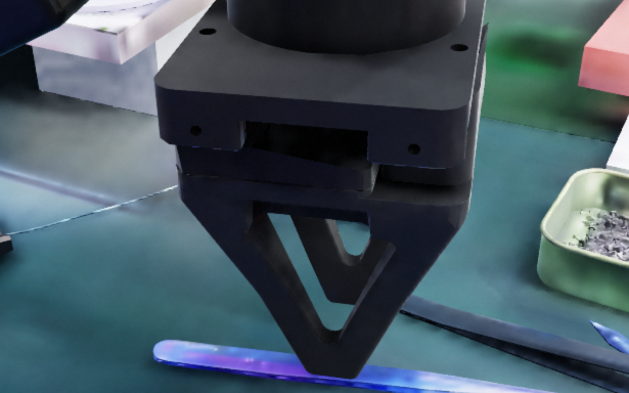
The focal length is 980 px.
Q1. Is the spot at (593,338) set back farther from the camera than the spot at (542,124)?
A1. no

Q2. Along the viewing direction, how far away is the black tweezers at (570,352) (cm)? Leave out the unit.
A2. 29.7

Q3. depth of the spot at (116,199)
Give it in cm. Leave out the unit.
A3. 38.2

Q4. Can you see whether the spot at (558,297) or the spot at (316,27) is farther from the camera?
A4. spot at (558,297)

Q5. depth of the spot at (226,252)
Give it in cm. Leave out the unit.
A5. 24.2

